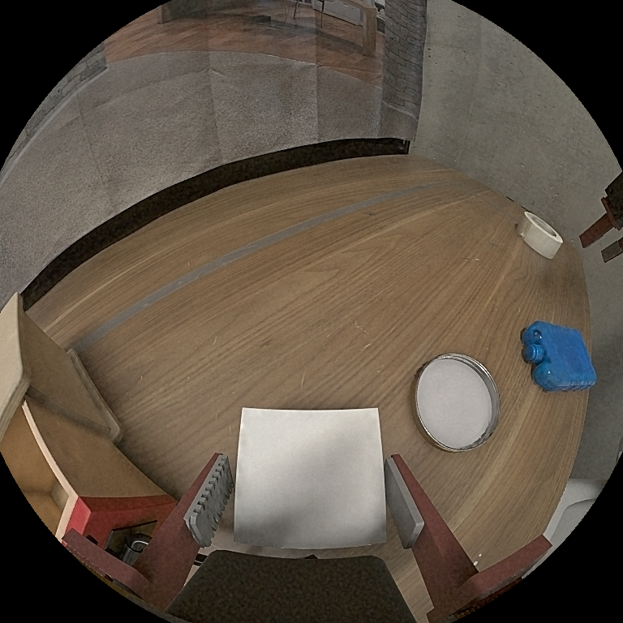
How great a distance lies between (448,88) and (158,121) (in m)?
0.92

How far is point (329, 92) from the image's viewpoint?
369 mm

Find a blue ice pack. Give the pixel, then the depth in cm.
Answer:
[567,349], 15.7 cm

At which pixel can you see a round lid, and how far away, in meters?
(444, 409), 0.158 meters

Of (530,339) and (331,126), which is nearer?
(530,339)

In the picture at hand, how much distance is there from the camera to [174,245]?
30.3 centimetres

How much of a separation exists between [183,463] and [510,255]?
1.734ft

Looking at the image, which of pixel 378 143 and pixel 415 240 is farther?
pixel 378 143

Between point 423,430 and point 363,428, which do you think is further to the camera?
point 423,430

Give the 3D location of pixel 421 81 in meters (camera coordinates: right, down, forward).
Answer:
(0.346, -0.724, 0.425)

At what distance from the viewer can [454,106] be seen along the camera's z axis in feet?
1.64

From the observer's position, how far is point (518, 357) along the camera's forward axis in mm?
185

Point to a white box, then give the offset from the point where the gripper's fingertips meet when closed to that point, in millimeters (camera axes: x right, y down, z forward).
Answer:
(298, 494), offset (-3, 2, -10)

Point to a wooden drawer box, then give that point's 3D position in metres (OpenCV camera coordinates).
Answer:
(66, 380), at (-0.213, 0.060, 0.118)

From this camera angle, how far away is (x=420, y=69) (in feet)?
1.28

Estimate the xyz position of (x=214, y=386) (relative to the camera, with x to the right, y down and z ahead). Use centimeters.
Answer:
(-7.9, 6.1, 17.4)

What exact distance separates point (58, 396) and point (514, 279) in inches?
21.03

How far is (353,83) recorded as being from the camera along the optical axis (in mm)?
373

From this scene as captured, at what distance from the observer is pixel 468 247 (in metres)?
0.31

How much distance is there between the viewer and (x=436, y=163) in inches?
26.61

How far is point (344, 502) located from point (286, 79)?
0.59 m
